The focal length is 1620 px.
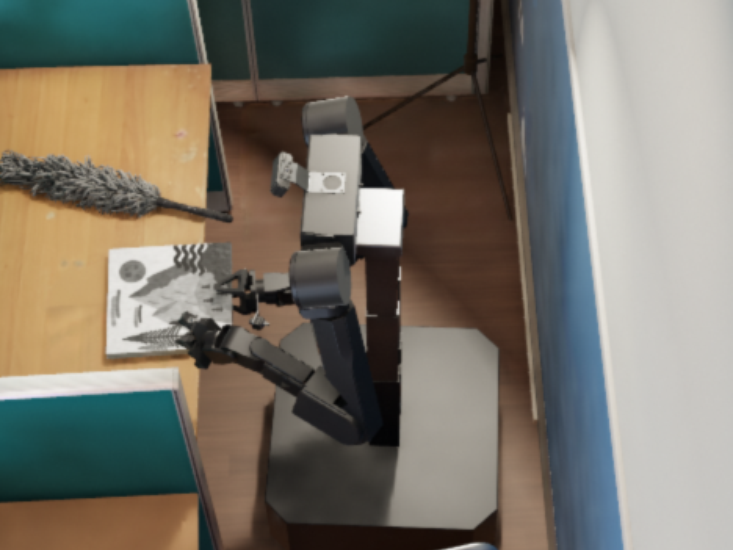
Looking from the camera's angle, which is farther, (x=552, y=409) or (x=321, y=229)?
(x=552, y=409)

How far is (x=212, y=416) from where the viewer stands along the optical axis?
4.619 m

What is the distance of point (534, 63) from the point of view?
4477 mm

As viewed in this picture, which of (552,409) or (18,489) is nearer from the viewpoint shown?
(18,489)

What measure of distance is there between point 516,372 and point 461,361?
1.023ft

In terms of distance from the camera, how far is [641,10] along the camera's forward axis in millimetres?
2697

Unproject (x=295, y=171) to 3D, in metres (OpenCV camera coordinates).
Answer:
(-0.150, -0.217, 3.401)

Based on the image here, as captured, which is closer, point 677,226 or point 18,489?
point 677,226

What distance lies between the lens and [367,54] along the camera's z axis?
5024 mm

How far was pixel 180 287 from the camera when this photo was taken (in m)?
3.946

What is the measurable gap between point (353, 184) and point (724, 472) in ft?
4.760

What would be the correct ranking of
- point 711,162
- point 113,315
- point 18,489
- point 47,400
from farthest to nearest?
1. point 113,315
2. point 18,489
3. point 47,400
4. point 711,162

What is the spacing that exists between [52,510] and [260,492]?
0.927 meters

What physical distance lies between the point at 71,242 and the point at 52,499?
690 millimetres

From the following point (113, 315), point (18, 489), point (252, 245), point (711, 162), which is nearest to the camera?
point (711, 162)

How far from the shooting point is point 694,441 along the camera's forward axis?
92.12 inches

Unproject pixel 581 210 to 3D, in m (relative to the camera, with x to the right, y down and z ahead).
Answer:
(0.474, -0.141, 3.547)

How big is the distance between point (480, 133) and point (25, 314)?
177.7 cm

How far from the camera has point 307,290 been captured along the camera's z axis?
3.318 metres

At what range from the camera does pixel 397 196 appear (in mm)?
3546

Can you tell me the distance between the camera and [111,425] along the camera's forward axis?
3409 mm

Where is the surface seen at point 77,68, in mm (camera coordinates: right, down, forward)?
(-775, -555, 4357)

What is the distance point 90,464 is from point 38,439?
0.518ft
